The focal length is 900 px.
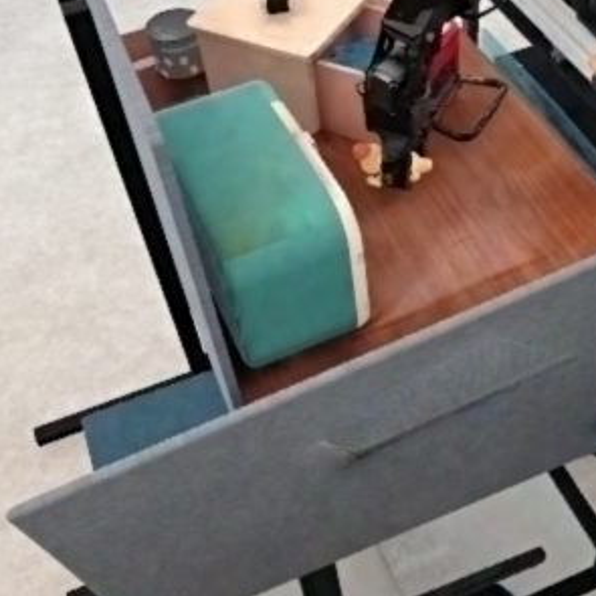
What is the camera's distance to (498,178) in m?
0.86

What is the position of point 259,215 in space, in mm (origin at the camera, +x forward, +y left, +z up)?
(644, 27, 59)

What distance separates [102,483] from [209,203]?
0.22 metres

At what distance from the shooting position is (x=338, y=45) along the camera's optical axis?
0.94 m

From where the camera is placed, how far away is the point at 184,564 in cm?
73.0

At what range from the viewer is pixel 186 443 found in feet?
1.78

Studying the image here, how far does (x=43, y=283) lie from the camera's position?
1760 mm

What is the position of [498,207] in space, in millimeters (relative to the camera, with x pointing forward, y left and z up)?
(833, -189, 86)

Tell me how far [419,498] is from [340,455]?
192mm

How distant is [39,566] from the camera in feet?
4.52

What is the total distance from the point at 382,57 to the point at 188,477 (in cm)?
38.2

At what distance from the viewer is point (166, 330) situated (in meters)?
1.65

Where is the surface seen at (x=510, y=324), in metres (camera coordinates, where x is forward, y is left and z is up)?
(0.611, -0.147, -0.018)

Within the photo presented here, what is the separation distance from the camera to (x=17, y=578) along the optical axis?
53.92 inches

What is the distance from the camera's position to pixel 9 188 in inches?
76.97

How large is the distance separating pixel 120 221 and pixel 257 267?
1262 mm

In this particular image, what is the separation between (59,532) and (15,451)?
1.00 m
